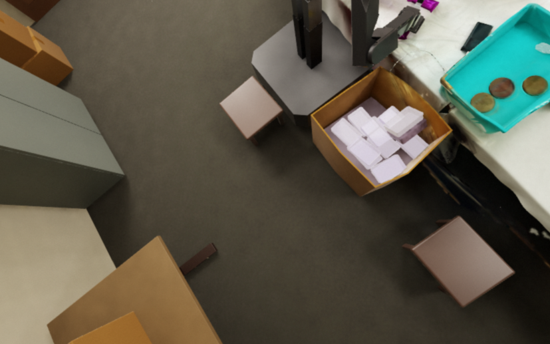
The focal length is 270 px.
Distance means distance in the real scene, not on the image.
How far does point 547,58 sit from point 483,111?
34.9 centimetres

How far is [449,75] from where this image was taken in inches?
50.42

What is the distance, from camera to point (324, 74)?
1703mm

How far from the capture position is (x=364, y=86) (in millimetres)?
1521

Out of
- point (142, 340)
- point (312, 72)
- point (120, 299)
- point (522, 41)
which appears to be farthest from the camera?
point (312, 72)

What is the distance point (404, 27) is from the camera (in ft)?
3.905

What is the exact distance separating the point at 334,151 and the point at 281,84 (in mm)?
599

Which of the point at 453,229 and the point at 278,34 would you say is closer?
the point at 453,229

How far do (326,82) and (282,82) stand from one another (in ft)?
0.897

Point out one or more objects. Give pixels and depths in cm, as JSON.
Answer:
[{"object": "translucent plastic box", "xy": [344, 133], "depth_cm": 161.9}, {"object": "low stool", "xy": [252, 104], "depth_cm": 174.8}, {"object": "reddish-brown disc", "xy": [504, 91], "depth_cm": 130.2}]

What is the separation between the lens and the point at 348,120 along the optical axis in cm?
166.9

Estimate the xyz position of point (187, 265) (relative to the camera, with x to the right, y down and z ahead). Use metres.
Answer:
(-0.629, 0.668, 1.844)

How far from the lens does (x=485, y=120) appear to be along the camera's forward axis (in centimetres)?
121.4

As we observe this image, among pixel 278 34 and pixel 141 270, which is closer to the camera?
pixel 141 270

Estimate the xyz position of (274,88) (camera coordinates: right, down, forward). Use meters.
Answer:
(-0.012, -0.543, 1.742)

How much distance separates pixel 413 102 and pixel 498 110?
332mm

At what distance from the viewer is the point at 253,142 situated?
1.860 m

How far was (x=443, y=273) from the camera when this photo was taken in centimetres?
141.7
